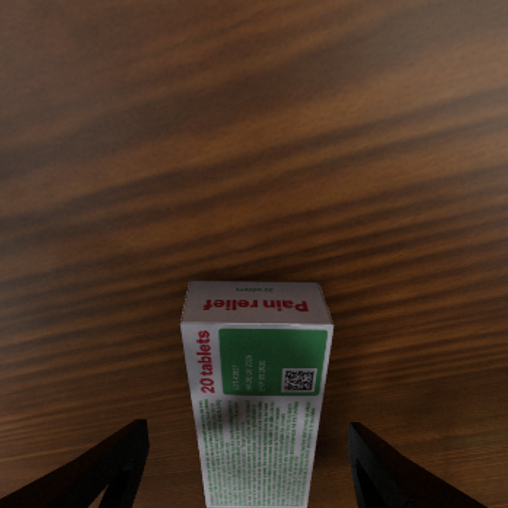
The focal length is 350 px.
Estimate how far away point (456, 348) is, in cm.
14.8
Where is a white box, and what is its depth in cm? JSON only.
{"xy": [255, 354], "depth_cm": 11.7}
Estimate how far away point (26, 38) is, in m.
0.093
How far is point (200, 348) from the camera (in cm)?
11.6
